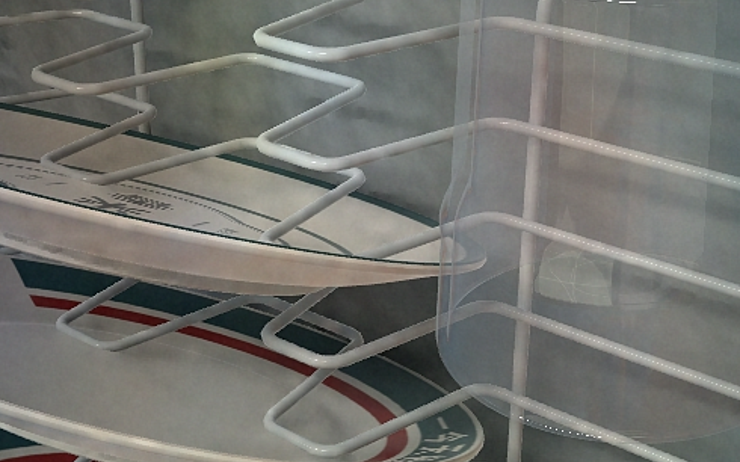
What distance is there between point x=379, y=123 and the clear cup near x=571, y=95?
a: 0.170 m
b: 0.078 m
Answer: a
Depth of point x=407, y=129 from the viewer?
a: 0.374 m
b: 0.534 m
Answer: a
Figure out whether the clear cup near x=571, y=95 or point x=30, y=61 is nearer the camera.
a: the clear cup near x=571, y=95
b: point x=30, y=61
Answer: a
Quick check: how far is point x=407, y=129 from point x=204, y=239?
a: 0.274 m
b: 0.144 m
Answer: b
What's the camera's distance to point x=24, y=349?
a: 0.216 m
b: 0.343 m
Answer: b
